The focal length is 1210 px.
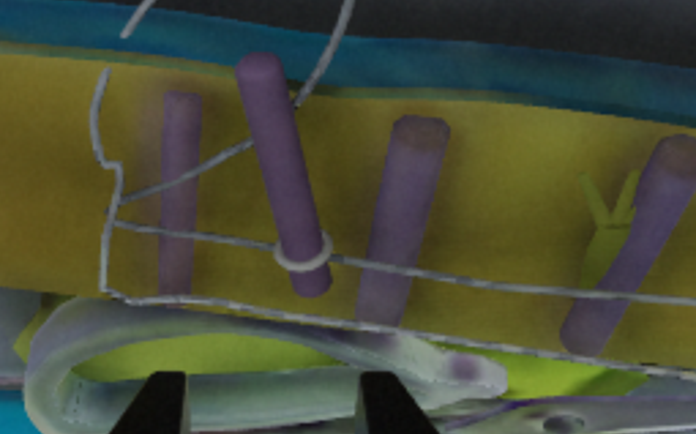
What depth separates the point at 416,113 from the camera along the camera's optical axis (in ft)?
0.499

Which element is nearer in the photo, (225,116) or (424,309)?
(225,116)

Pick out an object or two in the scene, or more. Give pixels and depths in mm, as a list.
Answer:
- purple stick (282, 181): 148 mm

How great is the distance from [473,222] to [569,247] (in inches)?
0.56

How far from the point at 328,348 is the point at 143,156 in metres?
0.056

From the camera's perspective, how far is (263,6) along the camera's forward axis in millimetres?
167

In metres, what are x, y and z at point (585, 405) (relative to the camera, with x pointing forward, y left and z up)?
(0.219, -0.042, -0.034)

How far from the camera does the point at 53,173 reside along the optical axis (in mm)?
162

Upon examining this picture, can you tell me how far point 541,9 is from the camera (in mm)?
169

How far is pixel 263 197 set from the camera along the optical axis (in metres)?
0.165

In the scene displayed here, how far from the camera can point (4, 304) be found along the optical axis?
0.222 m

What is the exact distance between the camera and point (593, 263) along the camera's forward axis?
167 millimetres

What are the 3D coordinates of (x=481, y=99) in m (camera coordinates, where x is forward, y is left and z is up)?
(0.149, -0.016, 0.014)

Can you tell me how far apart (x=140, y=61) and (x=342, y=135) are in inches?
1.08

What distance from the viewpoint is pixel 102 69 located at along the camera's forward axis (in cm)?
14.7
